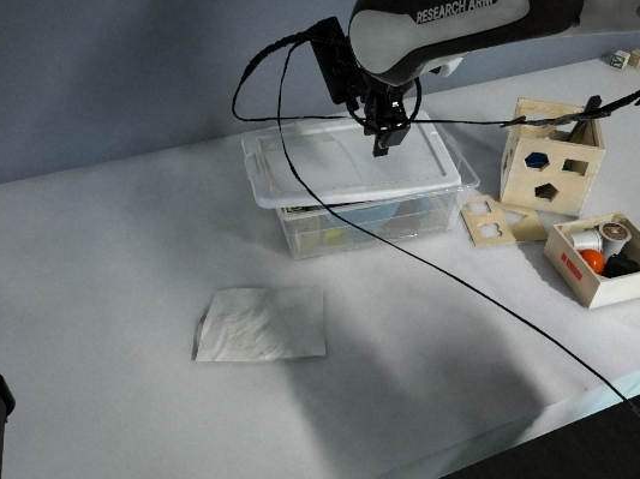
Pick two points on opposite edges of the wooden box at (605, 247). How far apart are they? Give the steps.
True size ~ 14.8 cm
Edges: (599, 216), (618, 302)
Size in the image = sqrt((618 - 599)**2 + (302 - 216)**2) = 88 px
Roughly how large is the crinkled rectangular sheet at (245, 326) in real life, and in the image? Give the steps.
True size ~ 18.2 cm
Edges: (198, 327), (322, 325)
Size in the image = sqrt((322 - 198)**2 + (327 - 325)**2) = 124 px
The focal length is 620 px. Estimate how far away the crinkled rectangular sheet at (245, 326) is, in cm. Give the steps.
Distance from the camera = focal length * true size / size in the image = 620 * 18.2 / 124 = 91.0 cm
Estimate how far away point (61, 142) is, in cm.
113.3
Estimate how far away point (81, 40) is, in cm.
102.9
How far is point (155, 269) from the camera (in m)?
0.991
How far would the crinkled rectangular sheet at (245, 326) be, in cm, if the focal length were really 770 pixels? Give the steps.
Distance from the camera = focal length * true size / size in the image = 770 * 18.2 / 124 = 113.0 cm
